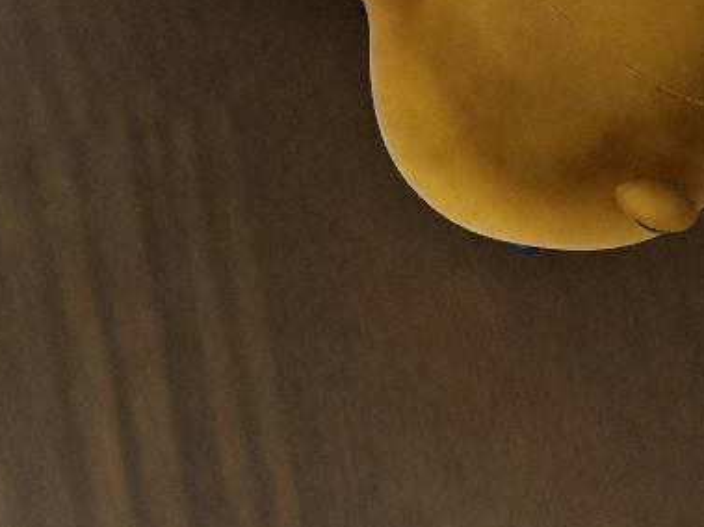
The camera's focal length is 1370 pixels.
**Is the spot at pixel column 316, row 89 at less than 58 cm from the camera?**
yes

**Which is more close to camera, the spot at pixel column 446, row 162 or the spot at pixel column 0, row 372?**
the spot at pixel column 446, row 162

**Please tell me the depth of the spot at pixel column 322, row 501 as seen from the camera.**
22.5 cm

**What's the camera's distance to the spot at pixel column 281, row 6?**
23.6 cm

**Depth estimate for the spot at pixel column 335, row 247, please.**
23.0 cm

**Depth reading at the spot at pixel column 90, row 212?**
23.5 cm

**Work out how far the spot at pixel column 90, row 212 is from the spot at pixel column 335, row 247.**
4.3 cm

